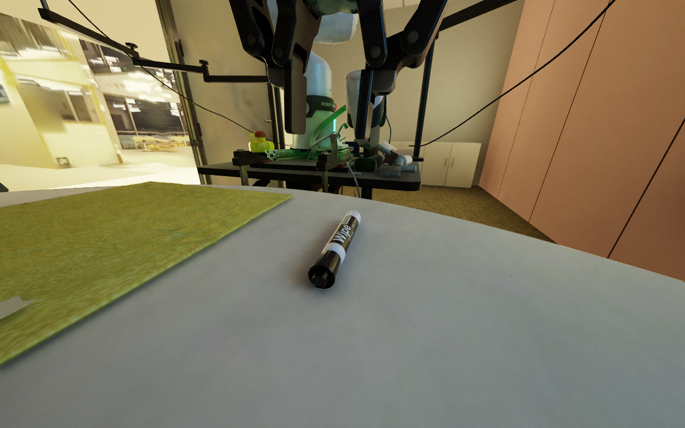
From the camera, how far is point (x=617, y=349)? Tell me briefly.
The depth is 102 mm.

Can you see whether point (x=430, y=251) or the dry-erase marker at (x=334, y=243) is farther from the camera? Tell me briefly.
Point (x=430, y=251), I'd say.

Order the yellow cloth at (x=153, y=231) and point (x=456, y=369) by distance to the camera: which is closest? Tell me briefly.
Going with point (x=456, y=369).

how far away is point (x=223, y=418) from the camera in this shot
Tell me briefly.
Looks like 77 mm.

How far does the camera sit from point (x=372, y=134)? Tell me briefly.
The camera is 495 mm from point (x=372, y=134).

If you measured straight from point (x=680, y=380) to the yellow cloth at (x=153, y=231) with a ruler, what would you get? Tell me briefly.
approx 373 mm

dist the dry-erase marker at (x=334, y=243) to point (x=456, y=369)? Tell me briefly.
Around 104 mm, point to point.

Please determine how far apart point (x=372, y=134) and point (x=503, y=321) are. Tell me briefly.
approx 457 mm

